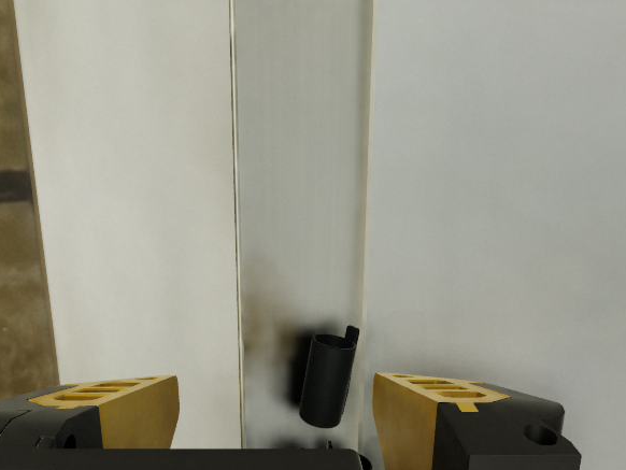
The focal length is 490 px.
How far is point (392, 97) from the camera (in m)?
0.165
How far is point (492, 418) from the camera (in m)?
0.096
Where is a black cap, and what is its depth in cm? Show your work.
Position in the image: (338, 362)
Edge pixels: (318, 427), (335, 335)
Size in the image = sqrt((335 - 318)^2 + (427 - 335)^2) = 94 px
True size ≈ 3.4 cm
Distance from the camera = focal length * true size / size in the image = 490 * 3.4 / 94 = 17.7 cm
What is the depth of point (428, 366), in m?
0.168
